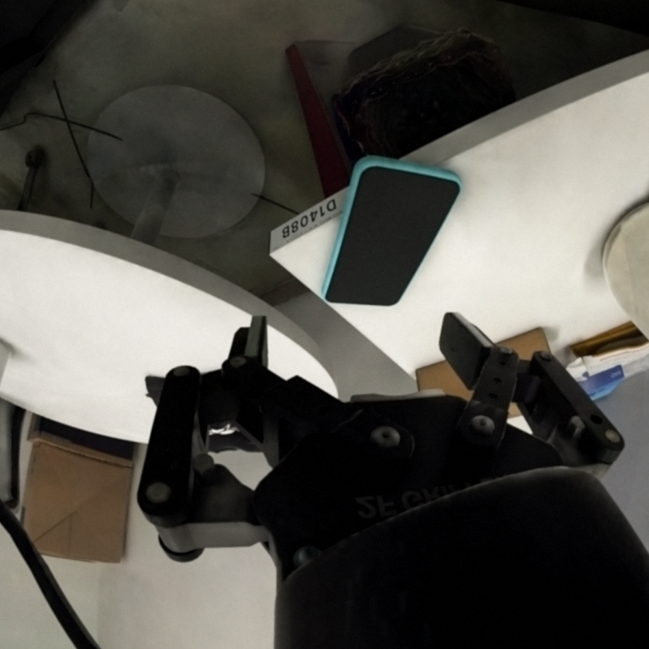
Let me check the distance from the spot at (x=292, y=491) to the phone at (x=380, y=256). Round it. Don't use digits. eight inches
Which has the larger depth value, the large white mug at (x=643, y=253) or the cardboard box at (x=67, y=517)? the cardboard box
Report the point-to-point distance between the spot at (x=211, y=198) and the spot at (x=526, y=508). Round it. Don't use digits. forty-five inches
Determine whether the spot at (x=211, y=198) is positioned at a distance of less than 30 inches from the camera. no
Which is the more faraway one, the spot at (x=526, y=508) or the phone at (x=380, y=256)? the phone at (x=380, y=256)
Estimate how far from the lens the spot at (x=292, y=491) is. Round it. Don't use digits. three inches
